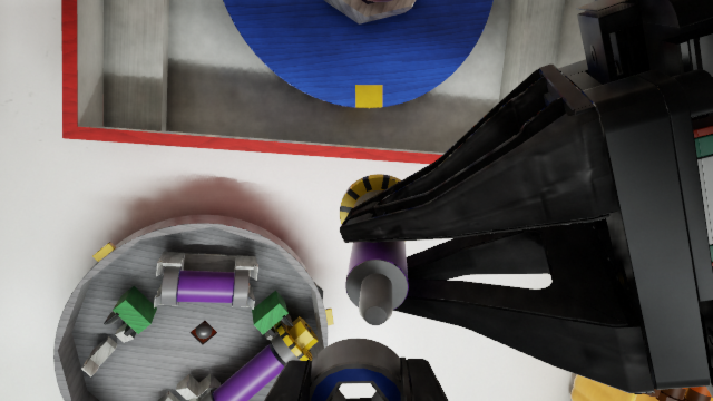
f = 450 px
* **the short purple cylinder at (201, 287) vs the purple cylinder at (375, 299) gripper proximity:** The purple cylinder.
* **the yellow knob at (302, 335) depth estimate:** 276 mm.
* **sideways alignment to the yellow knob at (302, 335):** 36 mm left.
